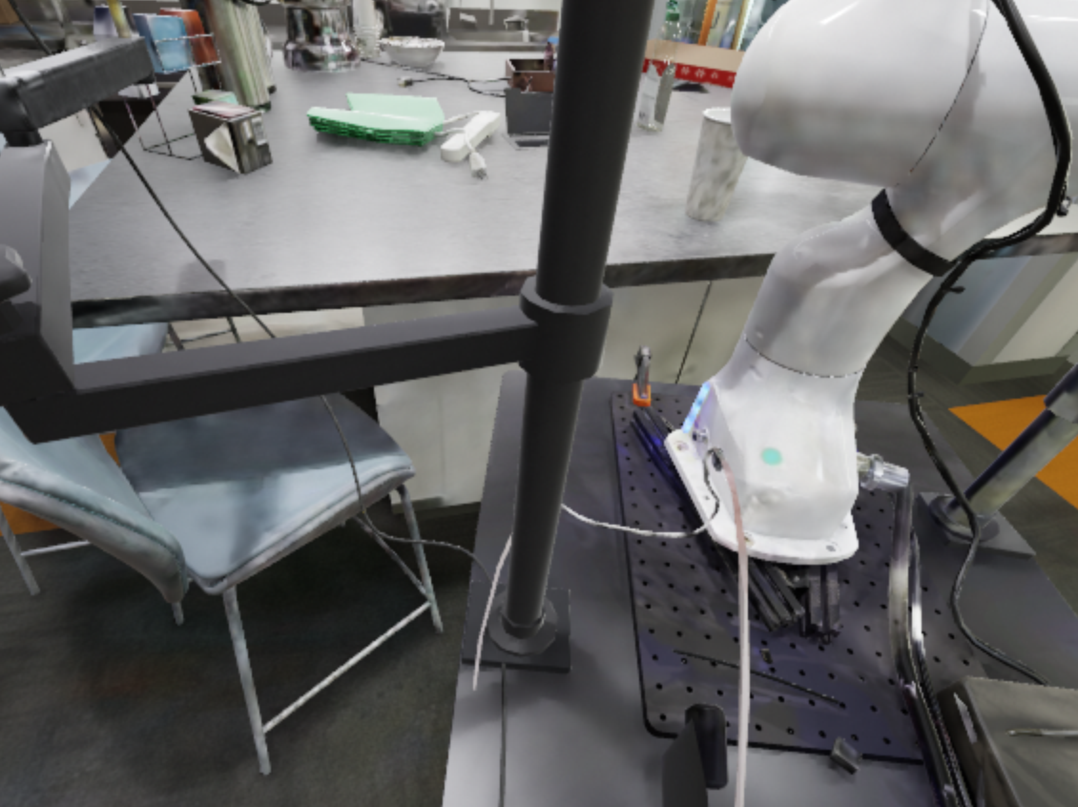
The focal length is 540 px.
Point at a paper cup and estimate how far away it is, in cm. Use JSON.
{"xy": [706, 178], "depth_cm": 86.0}
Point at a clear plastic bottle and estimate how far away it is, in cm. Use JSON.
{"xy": [663, 44], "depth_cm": 118.9}
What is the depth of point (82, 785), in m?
1.142
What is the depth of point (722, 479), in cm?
53.4
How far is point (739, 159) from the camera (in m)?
0.833
